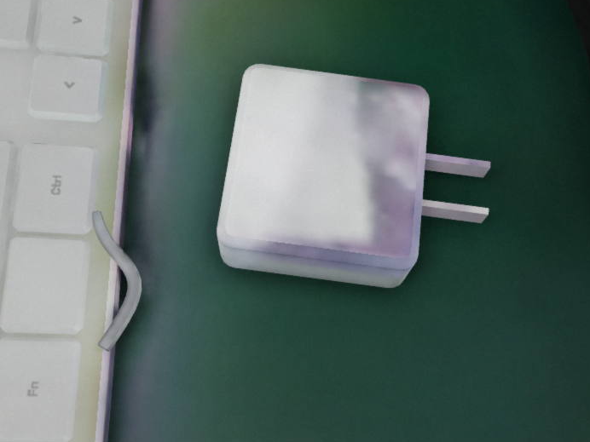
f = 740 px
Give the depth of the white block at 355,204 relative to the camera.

166 mm.

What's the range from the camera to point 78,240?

170 mm.

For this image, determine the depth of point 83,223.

172 mm.

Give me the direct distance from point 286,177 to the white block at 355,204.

17 mm.

